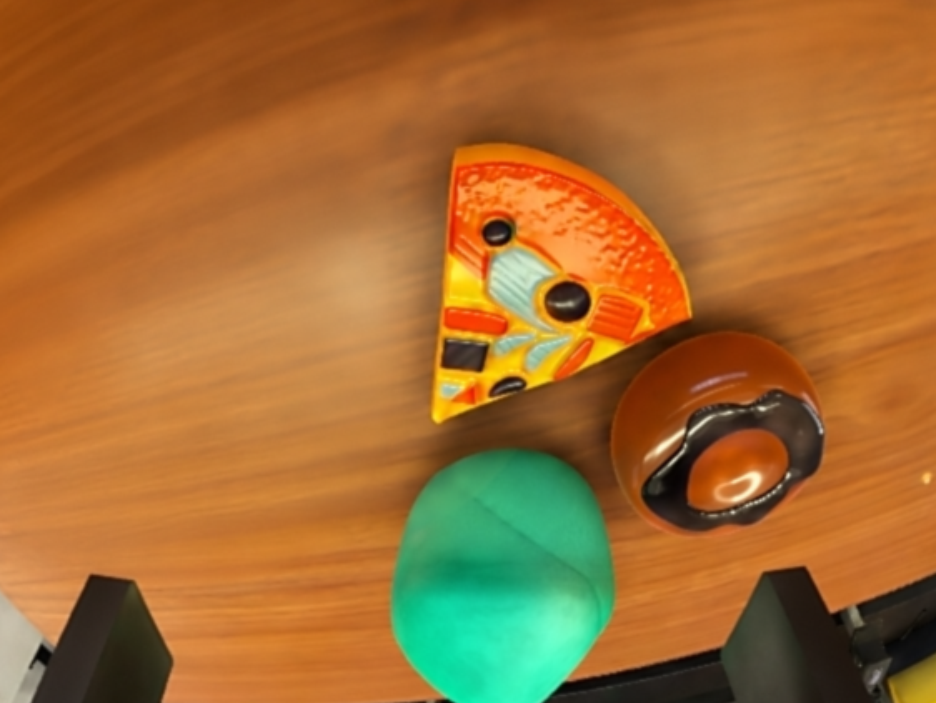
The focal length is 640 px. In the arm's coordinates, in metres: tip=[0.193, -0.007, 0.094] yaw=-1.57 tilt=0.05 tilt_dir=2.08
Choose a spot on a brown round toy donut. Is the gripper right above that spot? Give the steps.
Brown round toy donut: at (688, 460)
Going straight down, the gripper lands at: (455, 351)
Error right in the image ≈ 0.058 m
Error up in the image ≈ -0.023 m
Image right, in the arm's axes = (cos(yaw), sin(yaw)) = (cos(-1.57), sin(-1.57)) = (0.001, -1.000)
Image up, in the arm's axes = (-sin(yaw), cos(yaw)) = (1.000, 0.001)
Move = error right × image right + error up × image up = 0.058 × (0.001, -1.000) + (-0.023) × (1.000, 0.001) = (-0.023, -0.058) m
Target = tip + move = (0.193, -0.007) + (-0.023, -0.058) = (0.170, -0.065) m
Length of the move = √((-0.023)² + (-0.058)²) = 0.062 m
Lined up (within 0.02 m)? 0.062 ≥ 0.02, so no
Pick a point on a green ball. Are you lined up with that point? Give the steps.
Green ball: at (528, 610)
Going straight down, the gripper lands at: (455, 351)
Error right in the image ≈ 0.018 m
Error up in the image ≈ -0.045 m
Image right, in the arm's axes = (cos(yaw), sin(yaw)) = (cos(-1.57), sin(-1.57)) = (0.001, -1.000)
Image up, in the arm's axes = (-sin(yaw), cos(yaw)) = (1.000, 0.001)
Move = error right × image right + error up × image up = 0.018 × (0.001, -1.000) + (-0.045) × (1.000, 0.001) = (-0.045, -0.018) m
Target = tip + move = (0.193, -0.007) + (-0.045, -0.018) = (0.148, -0.025) m
Length of the move = √((-0.045)² + (-0.018)²) = 0.048 m
Lined up (within 0.02 m)? 0.048 ≥ 0.02, so no
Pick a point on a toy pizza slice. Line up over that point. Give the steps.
Toy pizza slice: at (537, 214)
Going straight down, the gripper lands at: (455, 351)
Error right in the image ≈ 0.016 m
Error up in the image ≈ 0.034 m
Image right, in the arm's axes = (cos(yaw), sin(yaw)) = (cos(-1.57), sin(-1.57)) = (0.001, -1.000)
Image up, in the arm's axes = (-sin(yaw), cos(yaw)) = (1.000, 0.001)
Move = error right × image right + error up × image up = 0.016 × (0.001, -1.000) + 0.034 × (1.000, 0.001) = (0.034, -0.016) m
Target = tip + move = (0.193, -0.007) + (0.034, -0.016) = (0.227, -0.023) m
Length of the move = √(0.034² + (-0.016)²) = 0.038 m
Lined up to begin with (within 0.02 m)? 0.038 ≥ 0.02, so no
